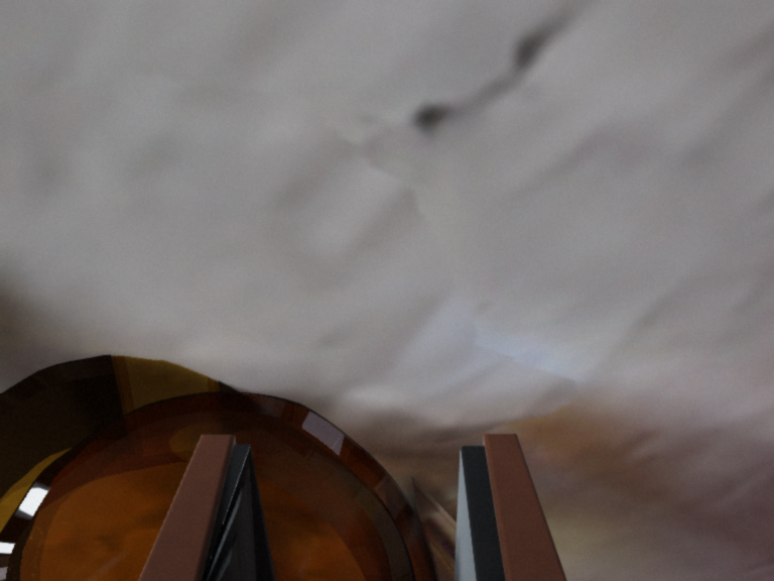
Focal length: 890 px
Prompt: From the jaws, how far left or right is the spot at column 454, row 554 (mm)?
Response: 19 millimeters right.

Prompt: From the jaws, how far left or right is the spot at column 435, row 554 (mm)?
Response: 15 millimeters right.

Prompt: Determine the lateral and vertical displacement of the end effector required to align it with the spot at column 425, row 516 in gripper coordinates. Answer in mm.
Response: 12 millimeters right and 51 millimeters down.

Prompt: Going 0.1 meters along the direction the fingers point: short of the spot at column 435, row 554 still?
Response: No.

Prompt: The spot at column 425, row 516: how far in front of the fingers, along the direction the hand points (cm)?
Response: ~5.7 centimeters.

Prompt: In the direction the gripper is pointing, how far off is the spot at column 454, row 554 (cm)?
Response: ~6.5 centimeters.

